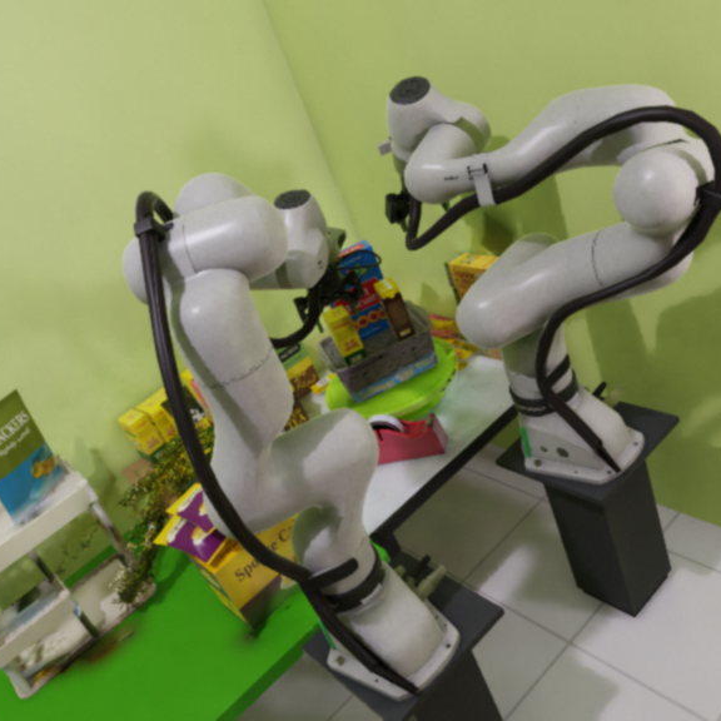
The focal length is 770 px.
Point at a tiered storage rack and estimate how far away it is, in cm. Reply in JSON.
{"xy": [43, 645], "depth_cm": 157.9}
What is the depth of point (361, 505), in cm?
109.8
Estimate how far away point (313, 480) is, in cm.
104.2
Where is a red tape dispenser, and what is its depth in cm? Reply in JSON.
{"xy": [423, 442], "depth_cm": 156.9}
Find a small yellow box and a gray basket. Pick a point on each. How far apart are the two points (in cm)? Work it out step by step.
Small yellow box: pixel (339, 331), depth ≈ 163.8 cm
Gray basket: pixel (404, 368), depth ≈ 170.0 cm
Offset in the image plane ≈ 16.4 cm
Depth offset = 170.0 - 163.8 = 6.2 cm
Straight-line distance = √(offset in the image plane² + depth offset²) = √(16.4² + 6.2²) = 17.5 cm
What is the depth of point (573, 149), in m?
1.05
